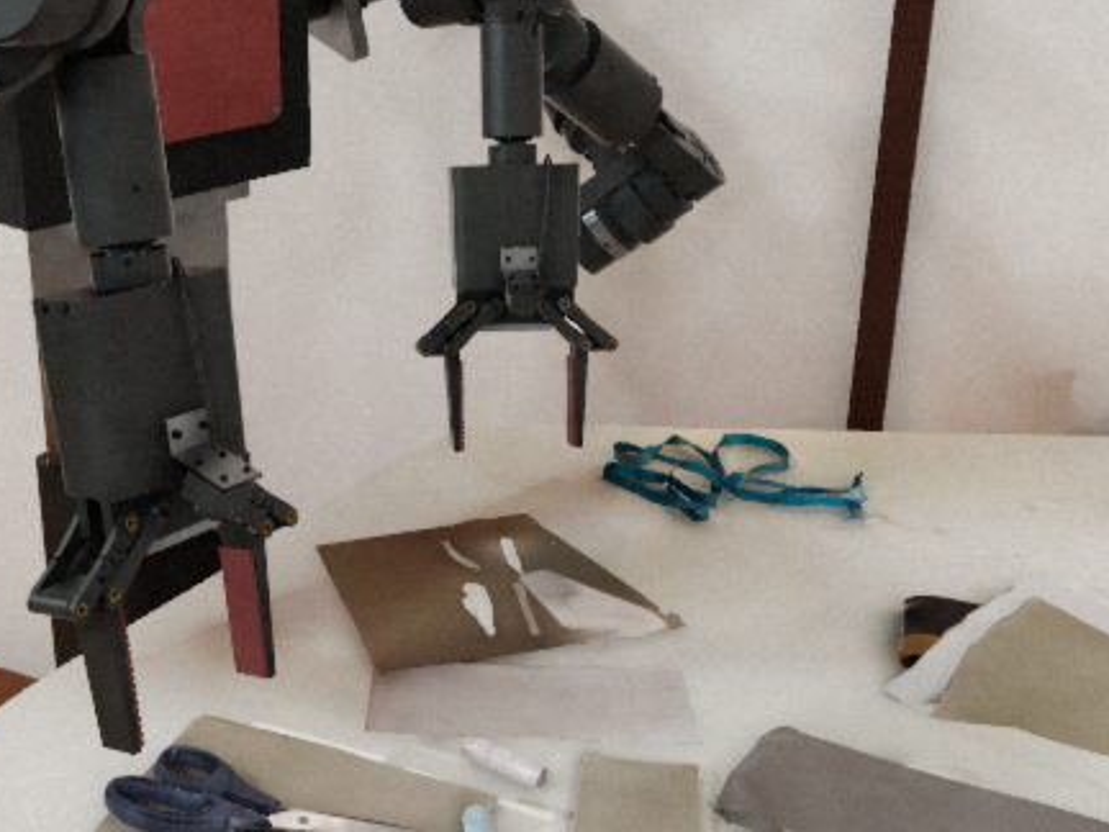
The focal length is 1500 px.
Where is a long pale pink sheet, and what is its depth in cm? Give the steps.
Location: (429, 704)
Opposite edges: (370, 694), (692, 708)
Size in pixels = √((692 - 370)² + (708 - 694)²) = 322 px
Actual size ≈ 21.7 cm
Depth = focal length · actual size / size in pixels = 1500 · 21.7 / 322 = 101.1 cm
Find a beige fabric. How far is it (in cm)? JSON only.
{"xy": [1087, 707], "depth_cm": 98.8}
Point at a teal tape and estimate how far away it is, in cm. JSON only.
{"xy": [853, 496], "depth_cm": 127.9}
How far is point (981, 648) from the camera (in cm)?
103.0
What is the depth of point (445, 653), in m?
1.066
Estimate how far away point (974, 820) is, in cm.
87.4
